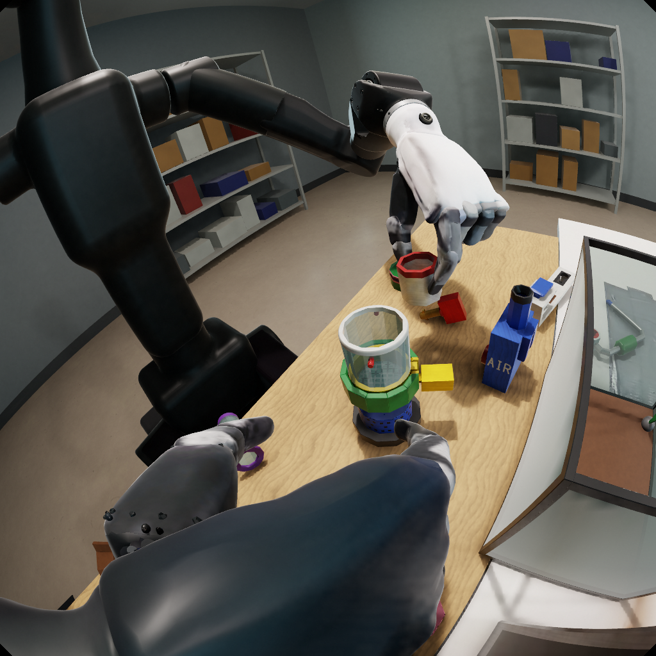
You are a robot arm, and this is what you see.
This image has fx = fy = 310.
> Pick the farther one: pixel (226, 84) or the yellow screen at (428, 378).
pixel (226, 84)
> Which is more close to camera, pixel (84, 82) or pixel (126, 442)?
pixel (84, 82)
> Is the chamber at (371, 344) out past 17 cm from the camera?
Yes
> the air pump at (519, 319) further from lens than pixel (128, 123)
No
> Report the depth value at pixel (405, 284). I need it in centimeters.
26.6
> Estimate depth: pixel (352, 271). I need it in centimeters.
199.5
